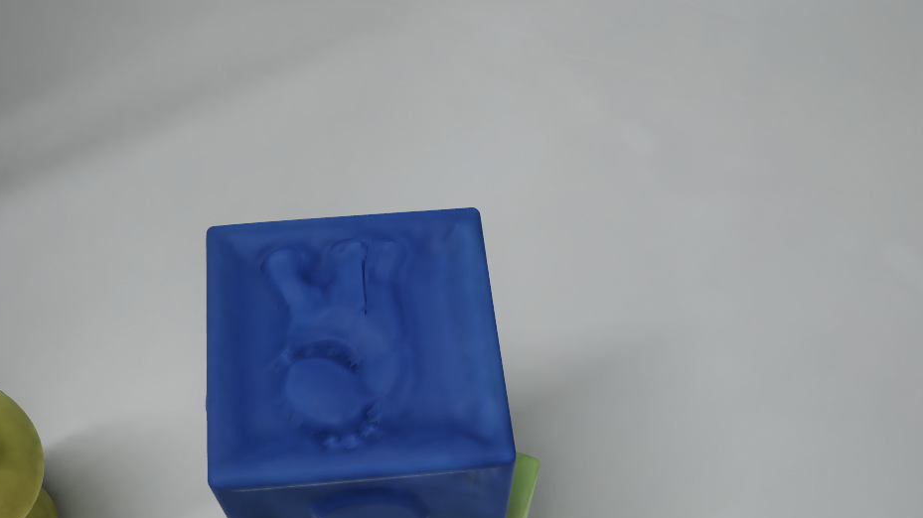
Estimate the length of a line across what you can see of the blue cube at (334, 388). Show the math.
Actual size ≈ 5.3 cm
Endpoints: (205, 399), (503, 375)
Apparent size = √((503 − 205)² + (399 − 375)²) = 299 px
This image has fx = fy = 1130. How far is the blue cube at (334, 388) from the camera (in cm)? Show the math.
Depth = focal length × actual size / apparent size = 1130 × 5.3 / 299 = 20.0 cm
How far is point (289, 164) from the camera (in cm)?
35.4
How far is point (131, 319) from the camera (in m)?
0.329
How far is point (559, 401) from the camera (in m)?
0.315
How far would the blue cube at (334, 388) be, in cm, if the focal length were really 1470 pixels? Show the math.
Depth = focal length × actual size / apparent size = 1470 × 5.3 / 299 = 26.1 cm
